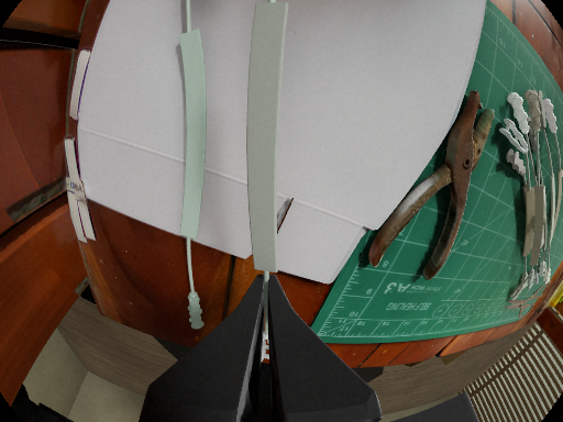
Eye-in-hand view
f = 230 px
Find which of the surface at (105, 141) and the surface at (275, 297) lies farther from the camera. The surface at (105, 141)
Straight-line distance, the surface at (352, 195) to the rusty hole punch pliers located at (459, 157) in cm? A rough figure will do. 7 centimetres
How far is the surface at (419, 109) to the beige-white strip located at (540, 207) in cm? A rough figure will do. 16 centimetres
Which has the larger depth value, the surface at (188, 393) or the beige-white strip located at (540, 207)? The beige-white strip located at (540, 207)
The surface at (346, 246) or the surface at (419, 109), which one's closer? The surface at (419, 109)
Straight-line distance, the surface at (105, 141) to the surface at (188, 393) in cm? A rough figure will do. 13 centimetres
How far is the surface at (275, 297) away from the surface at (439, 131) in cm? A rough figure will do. 11 centimetres
